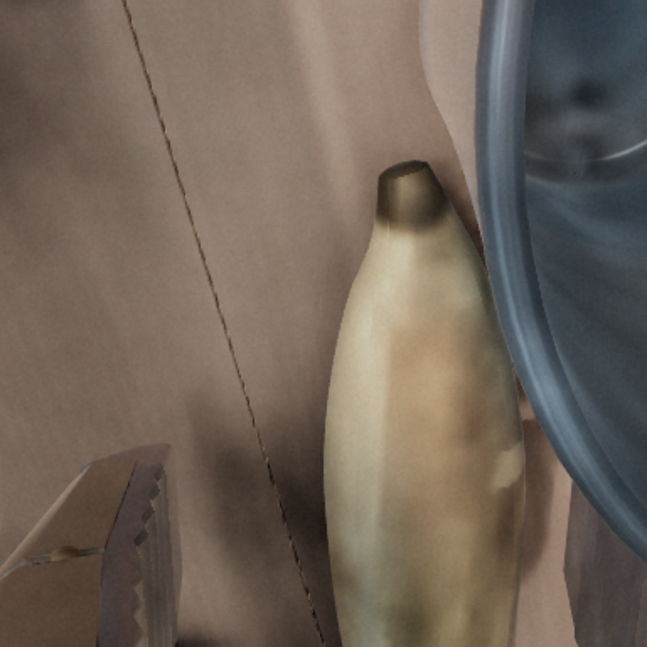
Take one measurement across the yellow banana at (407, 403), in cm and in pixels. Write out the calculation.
True size ≈ 3.1 cm
Edges: (326, 403), (518, 403)
Size in pixels = 518 - 326 = 192 px
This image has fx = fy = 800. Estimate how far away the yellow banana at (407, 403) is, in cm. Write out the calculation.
Depth = focal length * true size / size in pixels = 800 * 3.1 / 192 = 12.9 cm
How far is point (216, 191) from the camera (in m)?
0.14
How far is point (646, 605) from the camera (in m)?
0.09
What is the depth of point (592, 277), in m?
0.09
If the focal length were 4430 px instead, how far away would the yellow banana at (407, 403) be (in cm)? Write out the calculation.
Depth = focal length * true size / size in pixels = 4430 * 3.1 / 192 = 71.5 cm
